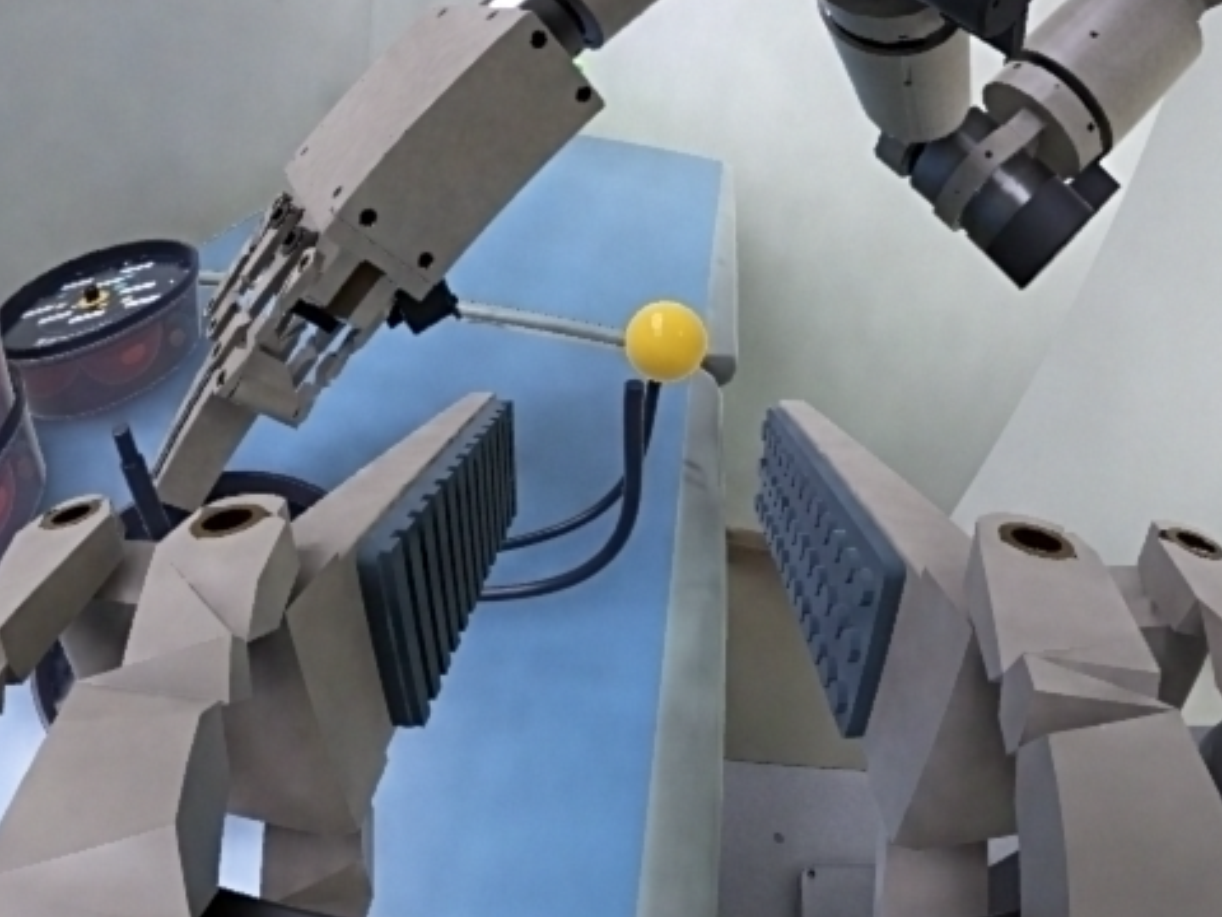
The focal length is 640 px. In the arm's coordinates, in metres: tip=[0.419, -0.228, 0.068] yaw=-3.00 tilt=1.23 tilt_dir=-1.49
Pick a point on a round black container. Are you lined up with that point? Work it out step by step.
Round black container: pixel (133, 291)
Where the gripper would land if it went straight down: (570, 749)
Offset right in the image ~ -0.256 m
Offset up in the image ~ 0.176 m
Image right, in the arm's axes = (cos(yaw), sin(yaw)) = (cos(-3.00), sin(-3.00)) = (-0.990, -0.141)
Image up, in the arm's axes = (-sin(yaw), cos(yaw)) = (0.141, -0.990)
Move = offset right * image right + offset up * image up = -0.256 * (-0.990, -0.141) + 0.176 * (0.141, -0.990) = (0.278, -0.138) m
Goal = tip + move = (0.419, -0.228) + (0.278, -0.138) = (0.697, -0.366) m
Length of the move = sqrt(0.278**2 + (-0.138)**2) = 0.310 m
Lined up (within 0.02 m)? 0.310 >= 0.02, so no
